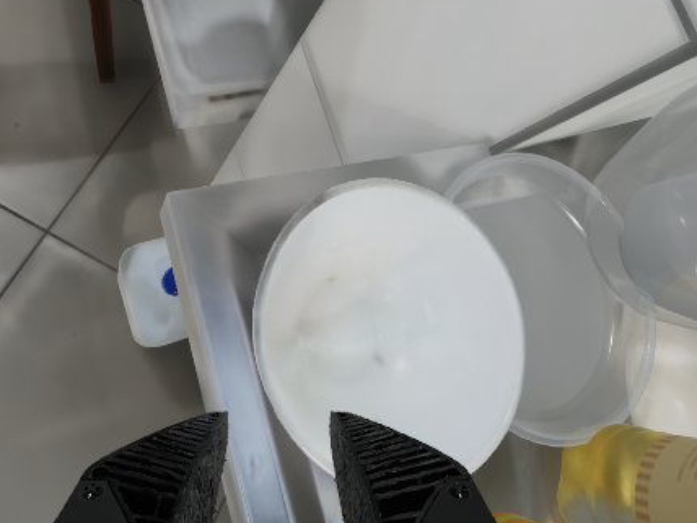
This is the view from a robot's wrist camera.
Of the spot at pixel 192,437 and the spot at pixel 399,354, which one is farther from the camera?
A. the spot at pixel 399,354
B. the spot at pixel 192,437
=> A.
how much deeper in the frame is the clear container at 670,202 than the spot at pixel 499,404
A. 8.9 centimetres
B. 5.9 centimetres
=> B.
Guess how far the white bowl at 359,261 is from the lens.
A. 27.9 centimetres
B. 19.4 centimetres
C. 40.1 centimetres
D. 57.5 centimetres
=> A.
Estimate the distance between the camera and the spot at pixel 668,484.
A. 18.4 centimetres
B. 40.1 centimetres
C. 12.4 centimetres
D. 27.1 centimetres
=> D.
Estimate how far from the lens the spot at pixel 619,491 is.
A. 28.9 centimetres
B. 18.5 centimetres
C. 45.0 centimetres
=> A.
